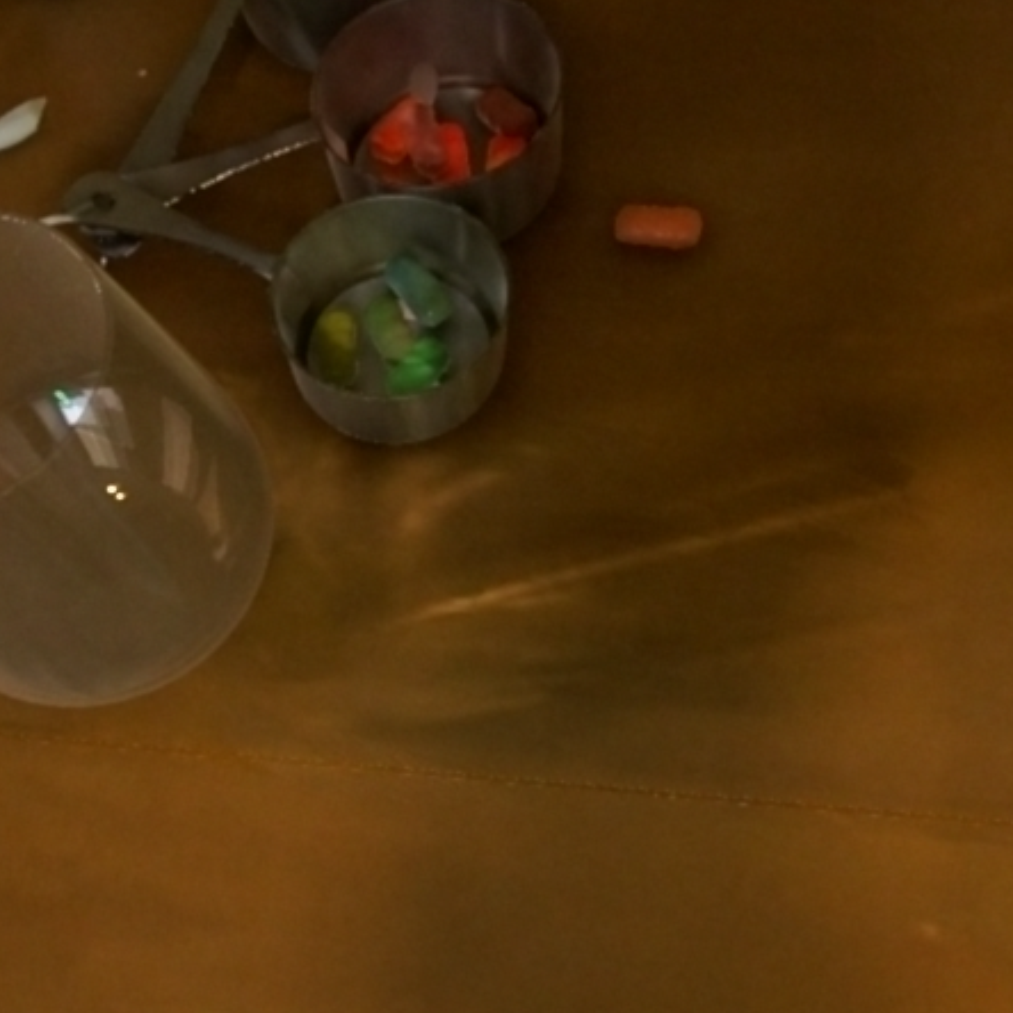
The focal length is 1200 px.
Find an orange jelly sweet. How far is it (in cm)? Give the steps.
Location: (662, 231)
Edges: (616, 223), (700, 229)
Size in the image = √((700 - 616)² + (229 - 223)²) = 84 px
Actual size ≈ 2.4 cm
Distance from the camera = focal length · actual size / size in the image = 1200 · 2.4 / 84 = 34.3 cm
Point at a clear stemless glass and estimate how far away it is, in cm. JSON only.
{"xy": [103, 519], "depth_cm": 23.6}
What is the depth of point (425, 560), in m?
0.325
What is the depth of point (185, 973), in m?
0.298
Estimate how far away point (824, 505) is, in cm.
31.5
